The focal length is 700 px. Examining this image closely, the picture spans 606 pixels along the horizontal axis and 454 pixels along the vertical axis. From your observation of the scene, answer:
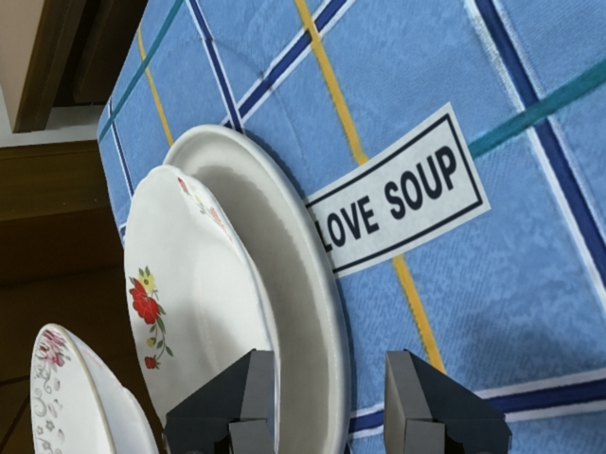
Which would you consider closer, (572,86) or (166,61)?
(572,86)

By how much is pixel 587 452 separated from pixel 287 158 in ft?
0.573

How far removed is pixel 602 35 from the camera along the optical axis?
0.602 feet

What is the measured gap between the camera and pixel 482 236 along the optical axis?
0.232 metres

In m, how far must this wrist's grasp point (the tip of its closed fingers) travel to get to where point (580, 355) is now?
0.076

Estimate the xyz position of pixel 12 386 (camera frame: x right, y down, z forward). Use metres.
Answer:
(-0.307, 0.169, 0.743)

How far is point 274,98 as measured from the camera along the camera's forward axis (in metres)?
0.323

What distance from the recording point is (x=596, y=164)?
0.192 meters

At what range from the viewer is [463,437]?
0.484 ft

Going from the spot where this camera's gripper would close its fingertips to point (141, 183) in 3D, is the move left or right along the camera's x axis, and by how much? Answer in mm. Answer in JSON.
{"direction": "left", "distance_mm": 97}

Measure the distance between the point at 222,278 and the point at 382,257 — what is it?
129 mm

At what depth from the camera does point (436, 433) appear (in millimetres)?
148

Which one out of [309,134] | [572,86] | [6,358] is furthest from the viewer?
[6,358]

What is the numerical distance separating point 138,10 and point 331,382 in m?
0.326

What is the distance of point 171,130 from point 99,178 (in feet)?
0.754

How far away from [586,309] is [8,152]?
0.524 m

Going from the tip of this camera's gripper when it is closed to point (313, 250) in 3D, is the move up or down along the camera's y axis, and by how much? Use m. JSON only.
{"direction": "up", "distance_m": 0.037}

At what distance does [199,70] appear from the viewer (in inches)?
15.10

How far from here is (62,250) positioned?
712mm

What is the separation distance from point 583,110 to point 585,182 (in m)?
0.020

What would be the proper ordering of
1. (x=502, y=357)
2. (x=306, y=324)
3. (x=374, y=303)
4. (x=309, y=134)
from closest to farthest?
(x=502, y=357)
(x=374, y=303)
(x=309, y=134)
(x=306, y=324)

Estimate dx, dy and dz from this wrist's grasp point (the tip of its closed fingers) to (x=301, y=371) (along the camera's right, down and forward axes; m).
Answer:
(-0.008, 0.023, 0.144)

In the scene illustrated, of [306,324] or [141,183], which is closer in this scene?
[306,324]

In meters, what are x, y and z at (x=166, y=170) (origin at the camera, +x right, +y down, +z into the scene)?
(-0.070, -0.029, 0.359)

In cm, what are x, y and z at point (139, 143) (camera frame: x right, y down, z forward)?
(-11.0, -5.6, 47.2)

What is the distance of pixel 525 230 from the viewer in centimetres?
21.7

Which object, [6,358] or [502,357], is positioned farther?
[6,358]
